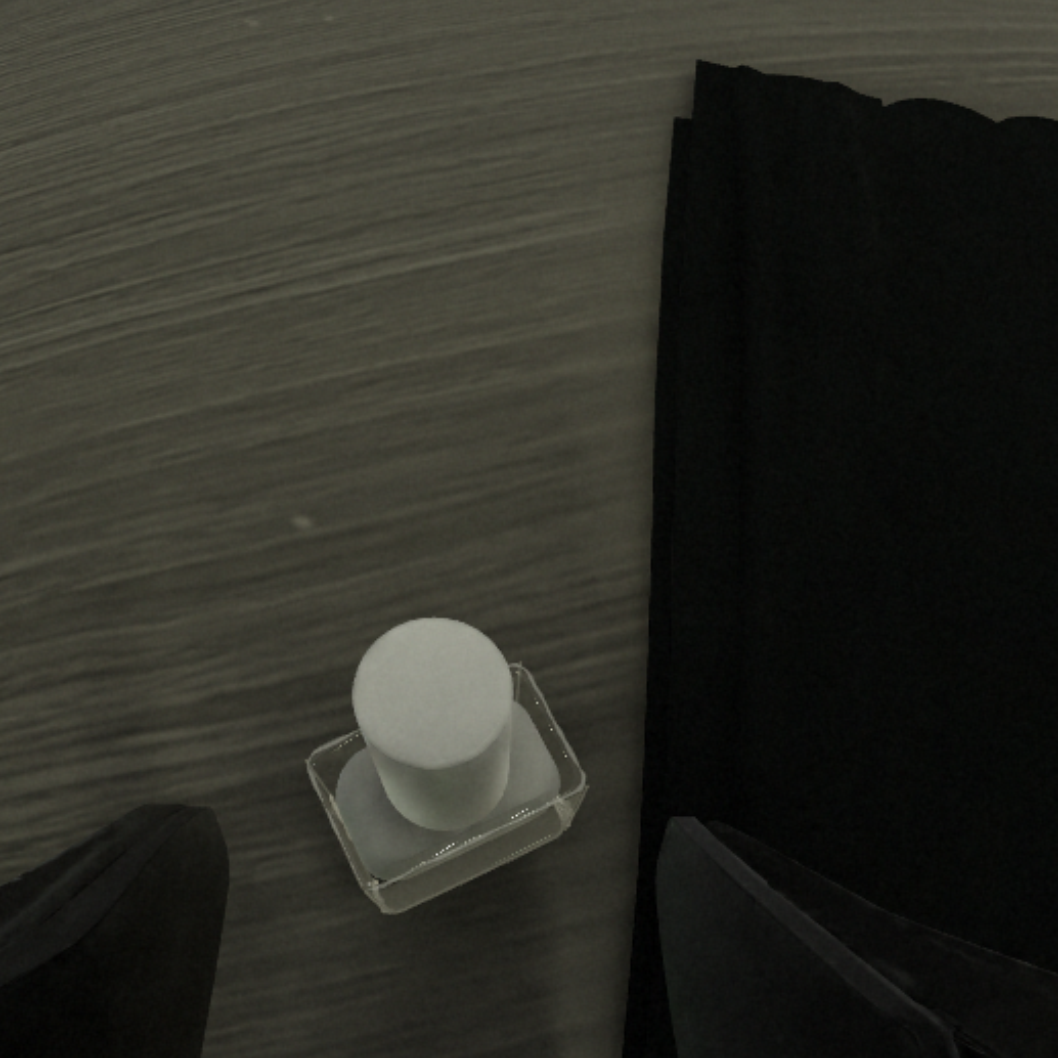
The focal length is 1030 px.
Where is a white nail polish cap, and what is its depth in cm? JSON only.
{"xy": [459, 717], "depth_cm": 9.8}
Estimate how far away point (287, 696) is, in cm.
16.6
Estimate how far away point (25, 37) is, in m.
0.254
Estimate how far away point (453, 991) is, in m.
0.144
